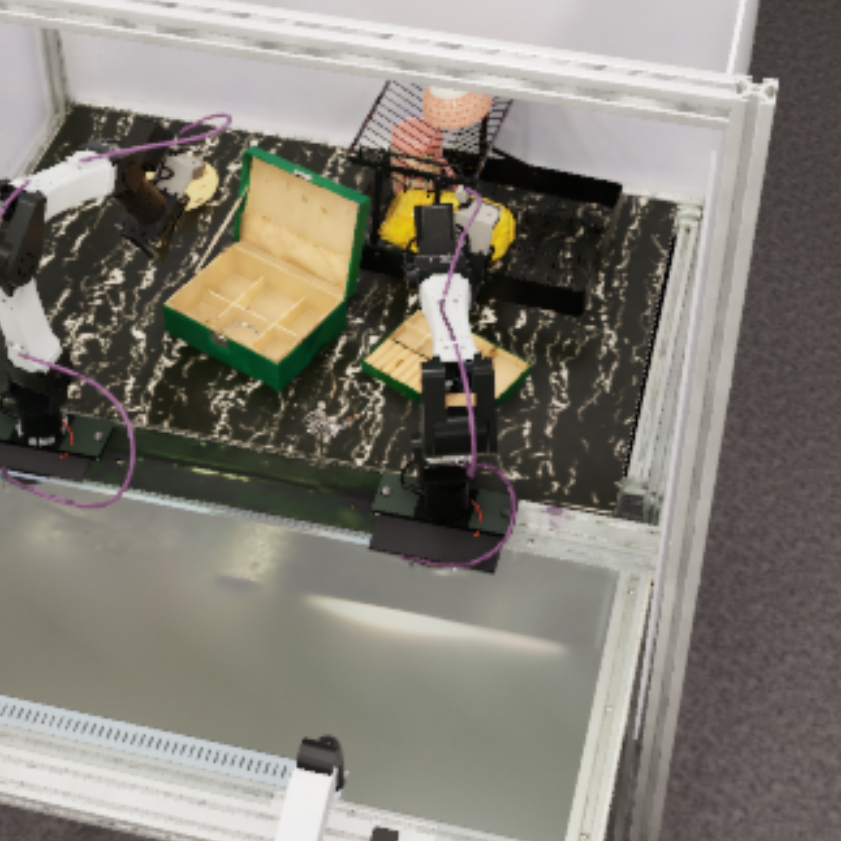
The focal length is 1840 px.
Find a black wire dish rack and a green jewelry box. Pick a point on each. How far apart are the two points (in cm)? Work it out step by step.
Black wire dish rack: pixel (509, 173), depth ≈ 310.9 cm
Green jewelry box: pixel (321, 230), depth ≈ 286.9 cm
Offset across the image ≈ 31.6 cm
Depth offset = 310.9 − 286.9 = 24.0 cm
Distance = √(offset across the image² + depth offset²) = √(31.6² + 24.0²) = 39.7 cm
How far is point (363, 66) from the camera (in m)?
1.80
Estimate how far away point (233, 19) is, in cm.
181.5
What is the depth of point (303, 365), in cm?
282.1
